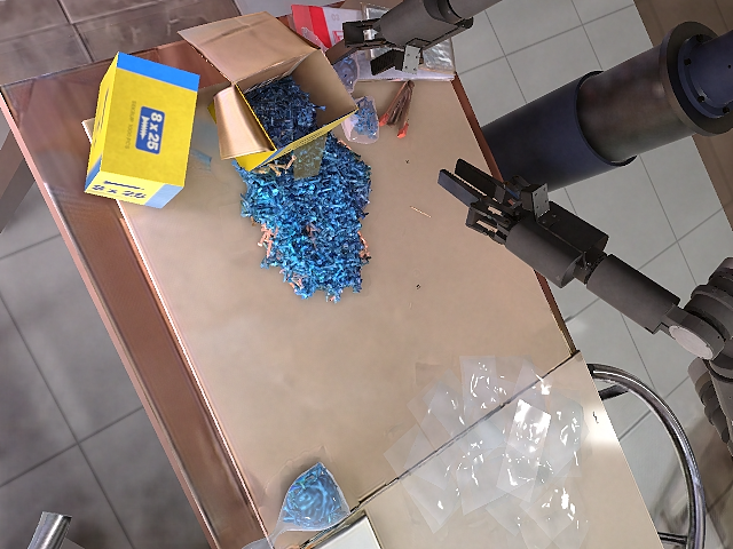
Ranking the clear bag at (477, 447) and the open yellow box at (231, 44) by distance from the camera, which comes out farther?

the clear bag

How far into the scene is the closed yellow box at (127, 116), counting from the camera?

about 89.3 cm

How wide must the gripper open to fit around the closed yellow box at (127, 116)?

about 12.0 cm

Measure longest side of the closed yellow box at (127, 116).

about 16.8 cm

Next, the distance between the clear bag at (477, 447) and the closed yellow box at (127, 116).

about 67.4 cm

